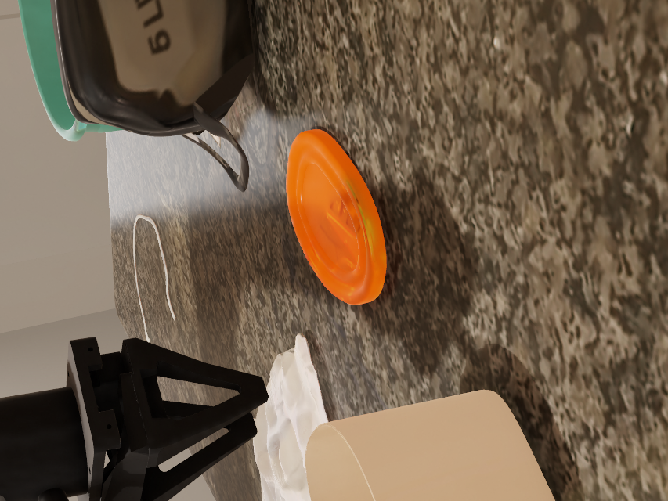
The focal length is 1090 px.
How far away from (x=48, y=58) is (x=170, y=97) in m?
0.41

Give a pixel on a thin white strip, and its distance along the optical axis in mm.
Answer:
(140, 216), 1190 mm

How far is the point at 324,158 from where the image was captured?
0.71 meters

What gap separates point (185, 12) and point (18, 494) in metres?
0.37

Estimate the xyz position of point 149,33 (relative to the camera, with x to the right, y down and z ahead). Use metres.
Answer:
(-0.129, -0.152, 0.760)

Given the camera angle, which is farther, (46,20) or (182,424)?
(46,20)

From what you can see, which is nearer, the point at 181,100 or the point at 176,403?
the point at 176,403

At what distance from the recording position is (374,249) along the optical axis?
0.67 metres

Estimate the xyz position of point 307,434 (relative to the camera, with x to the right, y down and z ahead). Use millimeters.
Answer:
(-20, 140, 829)

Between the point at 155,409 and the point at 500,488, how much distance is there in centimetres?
18.0

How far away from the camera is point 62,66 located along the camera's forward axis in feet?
2.56

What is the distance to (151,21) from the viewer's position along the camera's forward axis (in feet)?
2.49

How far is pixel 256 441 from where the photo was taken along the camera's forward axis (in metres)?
0.94

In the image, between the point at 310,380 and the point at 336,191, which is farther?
the point at 310,380

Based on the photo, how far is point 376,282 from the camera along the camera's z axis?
2.246 feet

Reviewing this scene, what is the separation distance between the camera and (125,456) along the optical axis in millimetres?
536

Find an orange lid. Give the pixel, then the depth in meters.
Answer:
(328, 221), 0.729 meters

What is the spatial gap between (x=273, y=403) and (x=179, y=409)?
27.1cm

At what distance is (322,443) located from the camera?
1.936ft

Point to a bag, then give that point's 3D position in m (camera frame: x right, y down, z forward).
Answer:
(157, 92), at (-0.126, -0.112, 0.772)
